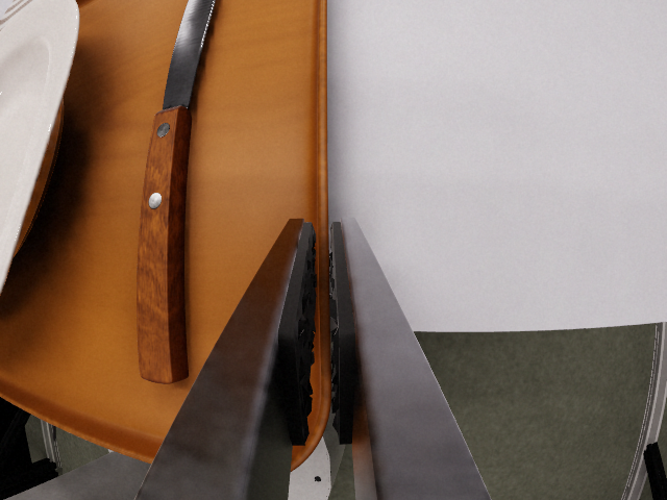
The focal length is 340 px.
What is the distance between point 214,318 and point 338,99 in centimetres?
9.0

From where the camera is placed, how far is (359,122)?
0.388ft

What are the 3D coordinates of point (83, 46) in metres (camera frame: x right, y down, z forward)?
(-0.153, -0.125, 0.145)

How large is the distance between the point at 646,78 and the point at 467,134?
109 millimetres

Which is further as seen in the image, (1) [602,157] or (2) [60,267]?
(2) [60,267]

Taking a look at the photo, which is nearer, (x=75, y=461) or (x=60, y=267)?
(x=60, y=267)

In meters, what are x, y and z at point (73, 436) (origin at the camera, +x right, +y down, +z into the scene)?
(-0.961, 0.691, 0.879)

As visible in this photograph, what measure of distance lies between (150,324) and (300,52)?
11.1 centimetres

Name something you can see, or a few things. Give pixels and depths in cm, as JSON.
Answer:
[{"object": "steak knife", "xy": [167, 145], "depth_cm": 10.7}]

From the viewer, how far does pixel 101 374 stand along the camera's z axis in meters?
0.11

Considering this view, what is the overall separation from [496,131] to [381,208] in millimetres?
52

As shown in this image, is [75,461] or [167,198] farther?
[75,461]

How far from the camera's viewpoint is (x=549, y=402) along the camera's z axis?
0.68 m

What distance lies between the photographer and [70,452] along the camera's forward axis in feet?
2.87

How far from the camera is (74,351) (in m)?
0.12

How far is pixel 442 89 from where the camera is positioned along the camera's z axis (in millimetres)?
115

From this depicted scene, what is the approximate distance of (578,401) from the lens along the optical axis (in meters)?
0.66

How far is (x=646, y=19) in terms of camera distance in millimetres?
101
